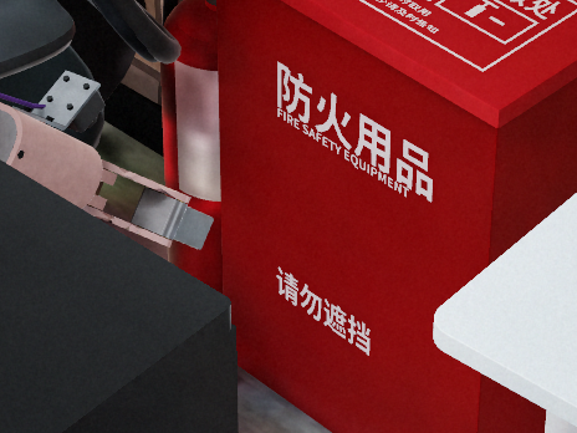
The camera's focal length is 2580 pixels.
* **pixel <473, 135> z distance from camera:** 2.24 m
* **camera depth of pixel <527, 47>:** 2.26 m
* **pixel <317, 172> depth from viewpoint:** 2.44 m
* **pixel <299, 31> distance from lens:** 2.35 m
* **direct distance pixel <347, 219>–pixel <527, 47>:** 0.28 m
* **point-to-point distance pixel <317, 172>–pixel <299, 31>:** 0.15 m
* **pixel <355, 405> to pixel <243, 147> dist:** 0.29 m
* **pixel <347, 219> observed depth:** 2.44 m
